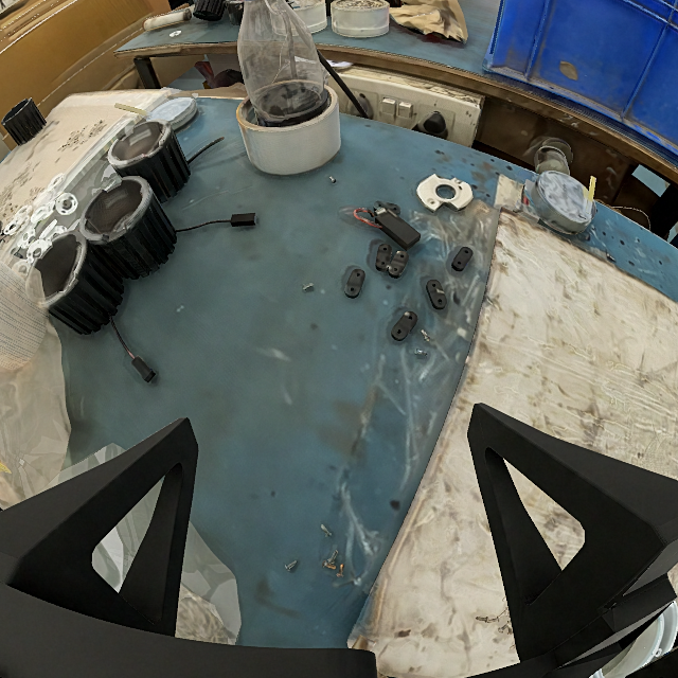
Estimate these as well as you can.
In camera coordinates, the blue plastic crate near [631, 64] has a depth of 0.257 m.
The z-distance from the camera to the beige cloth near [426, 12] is 0.417 m.
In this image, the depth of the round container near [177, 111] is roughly 0.323 m.
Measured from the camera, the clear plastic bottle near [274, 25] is 0.176 m away.
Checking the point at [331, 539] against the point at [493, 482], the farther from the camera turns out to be the point at [331, 539].
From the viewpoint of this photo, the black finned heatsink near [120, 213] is 0.247 m away.
